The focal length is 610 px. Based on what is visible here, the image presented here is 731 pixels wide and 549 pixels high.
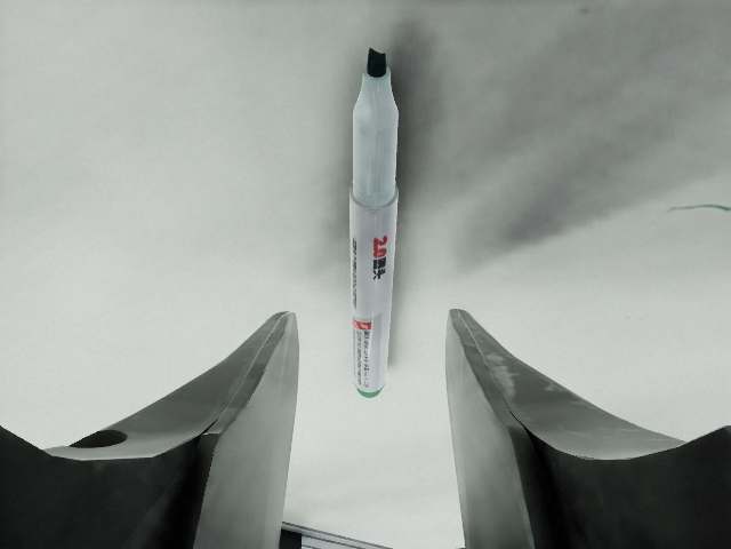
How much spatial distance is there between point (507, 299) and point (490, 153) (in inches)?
2.32

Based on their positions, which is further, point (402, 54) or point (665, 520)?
point (402, 54)

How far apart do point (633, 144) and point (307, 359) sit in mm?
123

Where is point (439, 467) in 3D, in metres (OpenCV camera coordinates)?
(0.038, 0.099, 0.311)

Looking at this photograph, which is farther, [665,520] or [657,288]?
[657,288]

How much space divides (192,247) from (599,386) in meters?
0.155

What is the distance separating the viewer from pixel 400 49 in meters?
0.102

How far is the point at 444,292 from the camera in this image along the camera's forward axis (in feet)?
0.548

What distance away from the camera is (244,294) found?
6.61 inches

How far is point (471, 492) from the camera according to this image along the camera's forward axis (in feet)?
0.361

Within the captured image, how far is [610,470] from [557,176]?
0.087 metres

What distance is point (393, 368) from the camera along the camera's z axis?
20.9 centimetres

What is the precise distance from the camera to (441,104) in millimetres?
112

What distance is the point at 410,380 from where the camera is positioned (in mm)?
218

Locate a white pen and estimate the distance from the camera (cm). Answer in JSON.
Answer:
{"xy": [369, 162], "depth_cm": 11.1}

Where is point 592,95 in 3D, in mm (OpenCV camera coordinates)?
(41, -32, 110)

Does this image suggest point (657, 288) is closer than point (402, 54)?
No

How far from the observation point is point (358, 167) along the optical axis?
0.375 feet
